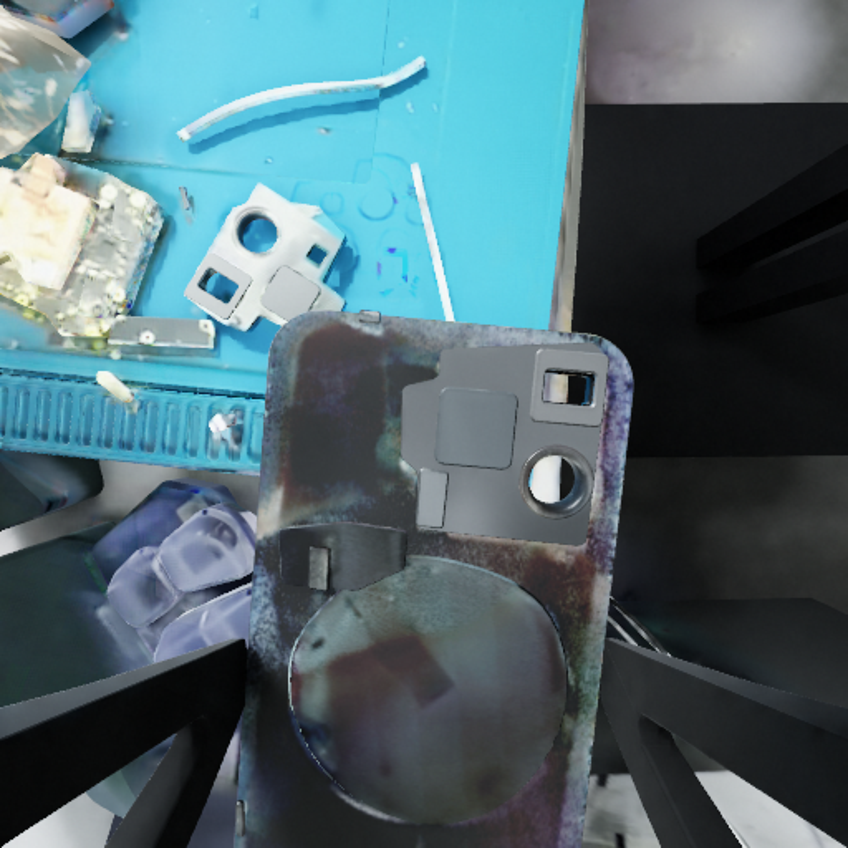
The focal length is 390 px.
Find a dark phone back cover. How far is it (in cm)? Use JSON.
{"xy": [423, 706], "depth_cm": 8.3}
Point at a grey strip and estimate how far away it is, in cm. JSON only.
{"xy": [121, 335], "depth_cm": 11.7}
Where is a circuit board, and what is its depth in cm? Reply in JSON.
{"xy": [83, 227], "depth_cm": 11.3}
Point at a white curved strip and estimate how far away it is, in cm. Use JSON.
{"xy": [421, 62], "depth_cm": 11.9}
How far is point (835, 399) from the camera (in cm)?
67.1
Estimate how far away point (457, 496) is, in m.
0.08
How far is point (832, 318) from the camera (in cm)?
66.8
